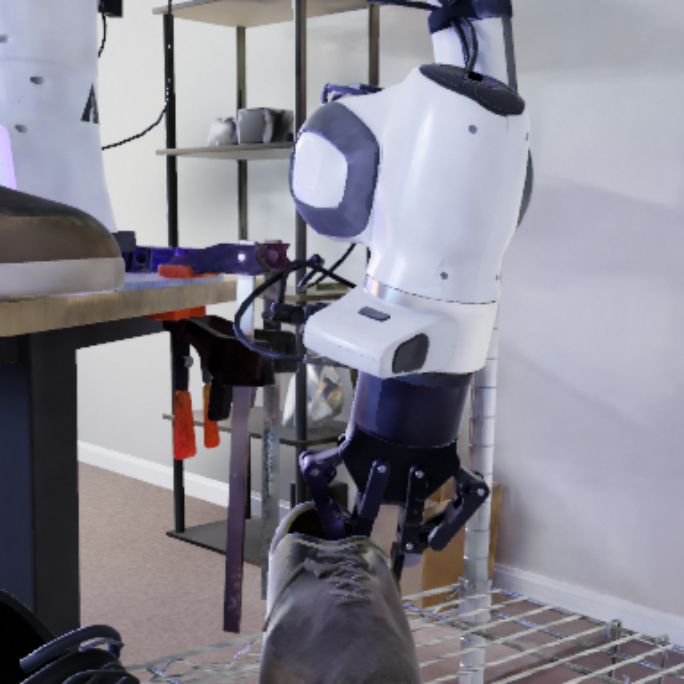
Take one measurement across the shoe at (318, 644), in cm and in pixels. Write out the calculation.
Physical span ~ 9.3 cm
Opposite edges: (263, 644), (414, 644)
Span in the image = 414 - 263 = 151 px
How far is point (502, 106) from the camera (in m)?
0.69
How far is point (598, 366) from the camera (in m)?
2.66
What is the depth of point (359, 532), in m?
0.81
